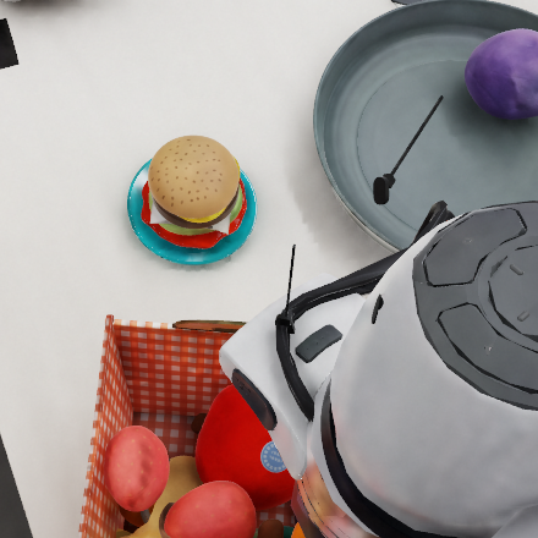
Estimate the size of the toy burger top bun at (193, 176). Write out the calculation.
Real size ≈ 6.4 cm
Endpoints: (162, 146), (224, 207)
Size in the image = √((224 − 162)² + (207 − 146)²) = 87 px
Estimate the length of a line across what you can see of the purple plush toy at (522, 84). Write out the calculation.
Real size ≈ 6.7 cm
Endpoints: (505, 32), (533, 117)
Size in the image = √((533 − 505)² + (117 − 32)²) = 89 px
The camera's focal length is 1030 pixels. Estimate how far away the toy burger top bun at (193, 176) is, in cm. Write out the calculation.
Distance = focal length × real size ÷ size in the image = 1030 × 6.4 ÷ 87 = 75.8 cm
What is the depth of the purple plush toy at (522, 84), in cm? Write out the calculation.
Distance = focal length × real size ÷ size in the image = 1030 × 6.7 ÷ 89 = 77.5 cm
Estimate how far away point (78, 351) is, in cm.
75.1
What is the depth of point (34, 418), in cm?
73.1
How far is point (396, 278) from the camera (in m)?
0.303
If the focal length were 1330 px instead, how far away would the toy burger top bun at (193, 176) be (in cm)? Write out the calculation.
Distance = focal length × real size ÷ size in the image = 1330 × 6.4 ÷ 87 = 97.8 cm
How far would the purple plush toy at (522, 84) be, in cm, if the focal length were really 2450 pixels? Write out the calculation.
Distance = focal length × real size ÷ size in the image = 2450 × 6.7 ÷ 89 = 184.4 cm
